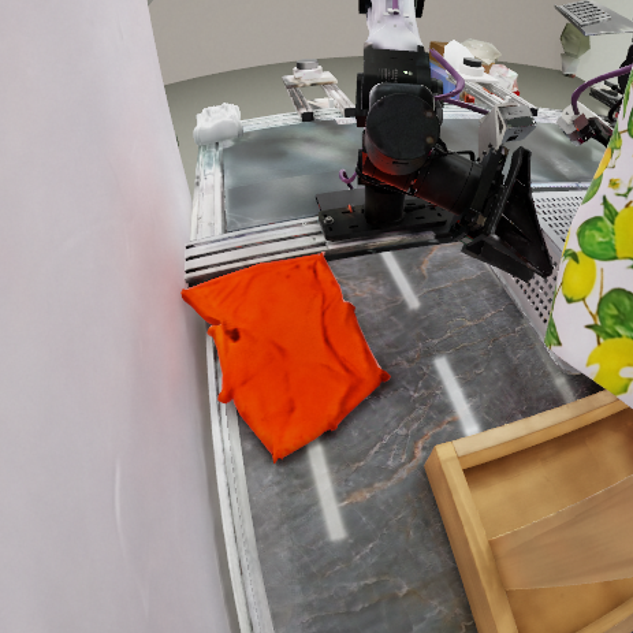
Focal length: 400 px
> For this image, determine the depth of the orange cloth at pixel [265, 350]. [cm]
Around 45.2cm
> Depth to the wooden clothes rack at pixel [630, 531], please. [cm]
Around 11.7cm
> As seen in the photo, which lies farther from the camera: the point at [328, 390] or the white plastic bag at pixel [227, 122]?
The white plastic bag at pixel [227, 122]
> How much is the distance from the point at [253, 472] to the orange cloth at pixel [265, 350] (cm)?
Around 13.8cm
